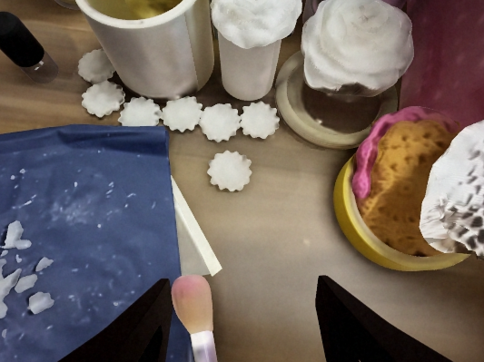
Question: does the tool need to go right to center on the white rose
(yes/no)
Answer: yes

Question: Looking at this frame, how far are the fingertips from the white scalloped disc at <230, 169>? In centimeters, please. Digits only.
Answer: 11.3

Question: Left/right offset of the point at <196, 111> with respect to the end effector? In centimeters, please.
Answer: 3.2 left

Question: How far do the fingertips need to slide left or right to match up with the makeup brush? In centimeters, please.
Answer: 2.9 left

